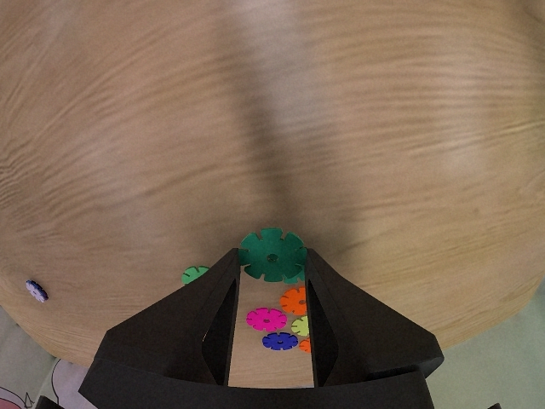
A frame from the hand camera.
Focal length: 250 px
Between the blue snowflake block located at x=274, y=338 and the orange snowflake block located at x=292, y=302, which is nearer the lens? orange snowflake block
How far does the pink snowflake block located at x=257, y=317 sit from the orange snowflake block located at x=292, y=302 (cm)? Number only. 3
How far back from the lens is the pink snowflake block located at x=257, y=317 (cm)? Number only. 18
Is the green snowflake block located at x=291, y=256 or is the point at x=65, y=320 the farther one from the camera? point at x=65, y=320
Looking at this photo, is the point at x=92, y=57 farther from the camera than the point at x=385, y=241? Nope.
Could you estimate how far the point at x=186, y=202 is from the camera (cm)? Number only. 13
